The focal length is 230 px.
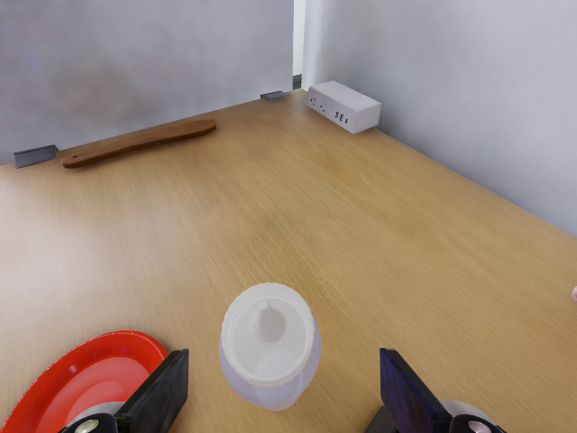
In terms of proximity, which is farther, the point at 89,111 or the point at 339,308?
the point at 89,111

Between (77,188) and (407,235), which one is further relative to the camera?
(77,188)

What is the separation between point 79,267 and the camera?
11.83 inches

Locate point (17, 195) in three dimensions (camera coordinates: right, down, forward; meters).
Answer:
(-0.448, -0.035, 0.386)

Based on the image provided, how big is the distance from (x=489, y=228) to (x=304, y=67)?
2.150 feet

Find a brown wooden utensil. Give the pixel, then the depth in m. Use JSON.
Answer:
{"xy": [205, 124], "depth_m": 0.527}

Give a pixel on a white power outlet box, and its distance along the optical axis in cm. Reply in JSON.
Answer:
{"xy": [330, 96], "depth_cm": 55.0}

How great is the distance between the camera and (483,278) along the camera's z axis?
0.980 ft

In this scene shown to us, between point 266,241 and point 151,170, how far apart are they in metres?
0.274

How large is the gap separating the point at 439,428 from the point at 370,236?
288 mm

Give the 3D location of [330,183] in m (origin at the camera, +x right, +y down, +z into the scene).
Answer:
(0.075, -0.059, 0.417)

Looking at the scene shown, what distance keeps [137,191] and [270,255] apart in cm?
26.3

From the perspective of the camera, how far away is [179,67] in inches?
20.41

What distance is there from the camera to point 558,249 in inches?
12.98

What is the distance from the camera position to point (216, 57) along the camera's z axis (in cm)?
54.8

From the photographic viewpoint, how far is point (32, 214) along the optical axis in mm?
359

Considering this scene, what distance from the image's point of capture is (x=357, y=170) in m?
0.444

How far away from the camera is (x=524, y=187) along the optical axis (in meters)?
0.405

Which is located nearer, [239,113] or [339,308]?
[339,308]
